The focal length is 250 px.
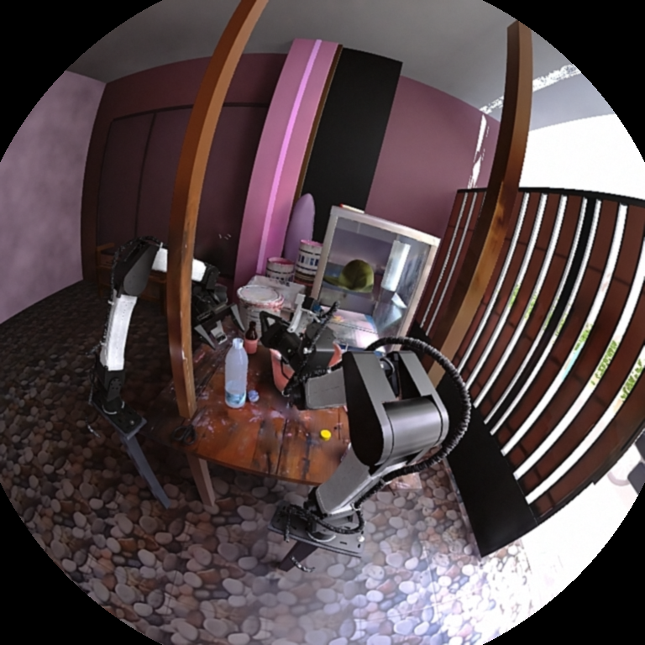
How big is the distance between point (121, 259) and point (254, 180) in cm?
162.4

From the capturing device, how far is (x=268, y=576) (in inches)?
25.30

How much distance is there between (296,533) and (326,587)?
773mm

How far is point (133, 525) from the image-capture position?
2.032 ft

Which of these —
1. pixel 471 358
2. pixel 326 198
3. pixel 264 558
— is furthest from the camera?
pixel 326 198

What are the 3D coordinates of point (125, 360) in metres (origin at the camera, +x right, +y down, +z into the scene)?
(-1.578, 0.306, 1.536)

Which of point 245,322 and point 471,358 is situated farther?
point 471,358

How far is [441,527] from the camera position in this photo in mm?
964

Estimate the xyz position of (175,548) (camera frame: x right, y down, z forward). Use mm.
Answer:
(-641, 990, 621)

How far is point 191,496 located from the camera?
0.89 meters

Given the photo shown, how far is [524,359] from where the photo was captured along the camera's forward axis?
3.282 feet

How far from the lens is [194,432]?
0.55m

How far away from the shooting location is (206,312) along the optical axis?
634 mm

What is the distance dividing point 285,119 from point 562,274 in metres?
2.12

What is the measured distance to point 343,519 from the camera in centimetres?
36.8

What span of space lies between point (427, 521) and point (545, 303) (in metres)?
1.35

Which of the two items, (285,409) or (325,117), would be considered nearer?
(285,409)
